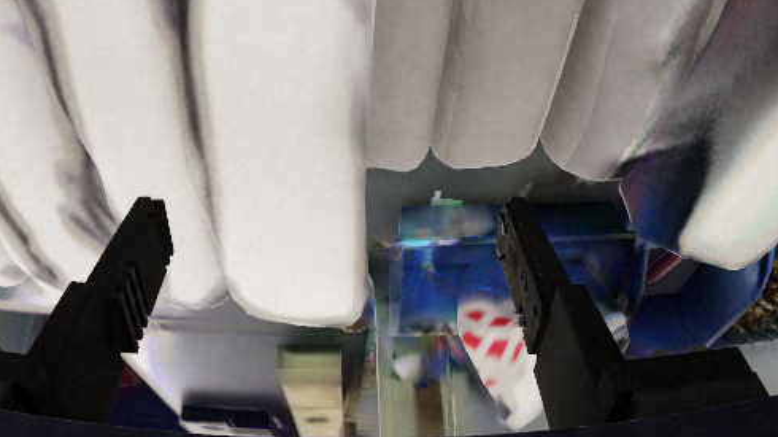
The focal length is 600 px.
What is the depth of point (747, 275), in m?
0.455
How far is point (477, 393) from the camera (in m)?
0.539
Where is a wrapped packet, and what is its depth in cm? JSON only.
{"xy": [246, 27], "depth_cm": 15.7}
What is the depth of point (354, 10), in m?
0.152
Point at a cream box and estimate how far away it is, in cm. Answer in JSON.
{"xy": [305, 372], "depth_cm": 65.0}
